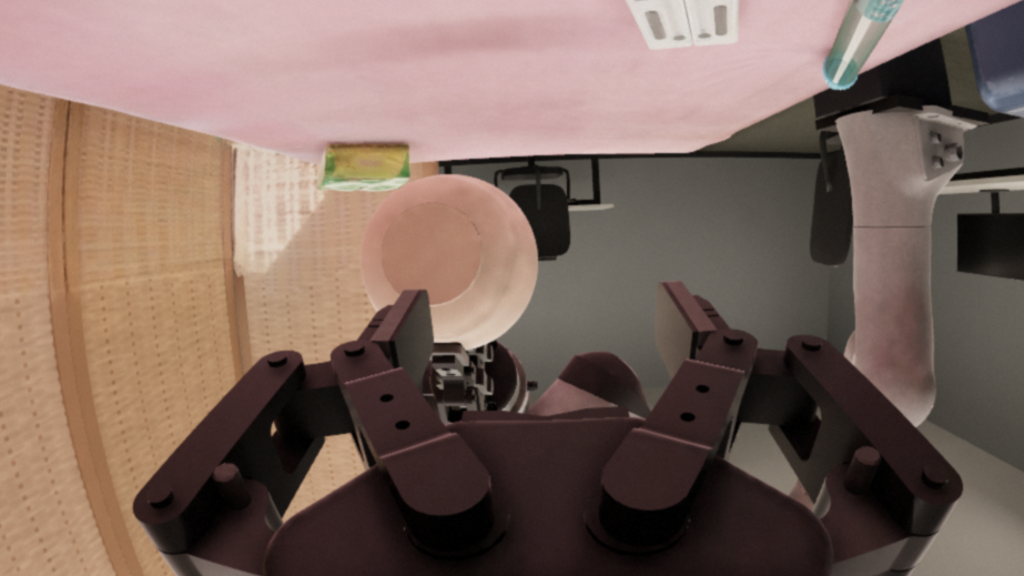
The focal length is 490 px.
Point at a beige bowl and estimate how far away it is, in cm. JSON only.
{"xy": [494, 280], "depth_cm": 26.1}
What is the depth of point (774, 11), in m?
0.26
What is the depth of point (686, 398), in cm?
7.7
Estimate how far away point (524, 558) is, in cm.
5.4
